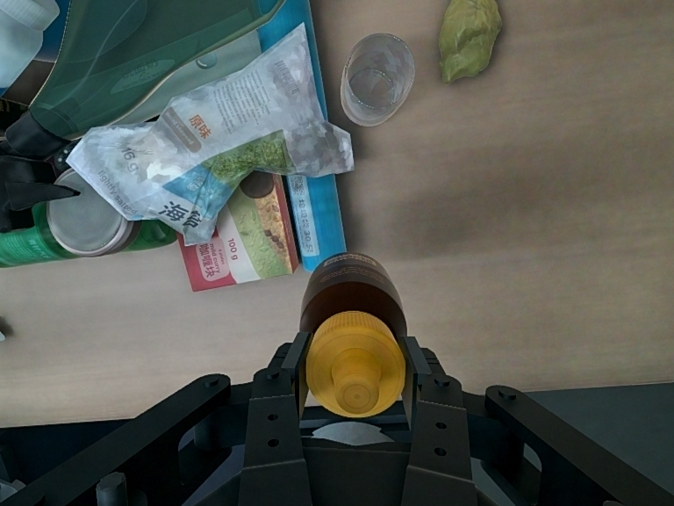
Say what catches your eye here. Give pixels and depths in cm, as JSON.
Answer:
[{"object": "clear cup", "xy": [369, 92], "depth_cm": 29.1}]

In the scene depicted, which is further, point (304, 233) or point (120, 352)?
point (120, 352)

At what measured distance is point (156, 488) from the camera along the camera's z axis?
8.2 cm

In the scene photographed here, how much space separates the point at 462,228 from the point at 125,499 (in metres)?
0.311

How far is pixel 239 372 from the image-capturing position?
0.370m

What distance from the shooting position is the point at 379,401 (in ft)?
0.445

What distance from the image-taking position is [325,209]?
0.283 m

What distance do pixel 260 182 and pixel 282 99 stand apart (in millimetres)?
72

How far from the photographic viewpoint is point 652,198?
0.306 m

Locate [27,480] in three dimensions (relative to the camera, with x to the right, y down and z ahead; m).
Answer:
(-0.408, 0.299, 0.442)

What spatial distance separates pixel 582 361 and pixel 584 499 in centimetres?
34.1

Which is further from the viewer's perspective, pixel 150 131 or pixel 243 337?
pixel 243 337

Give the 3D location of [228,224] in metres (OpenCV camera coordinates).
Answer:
(-0.098, -0.026, 0.302)

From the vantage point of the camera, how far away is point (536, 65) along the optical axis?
0.948 ft

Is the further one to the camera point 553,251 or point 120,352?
point 120,352

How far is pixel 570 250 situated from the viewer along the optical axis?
32.1cm

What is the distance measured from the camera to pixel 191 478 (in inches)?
3.68

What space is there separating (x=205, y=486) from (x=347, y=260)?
1.419ft
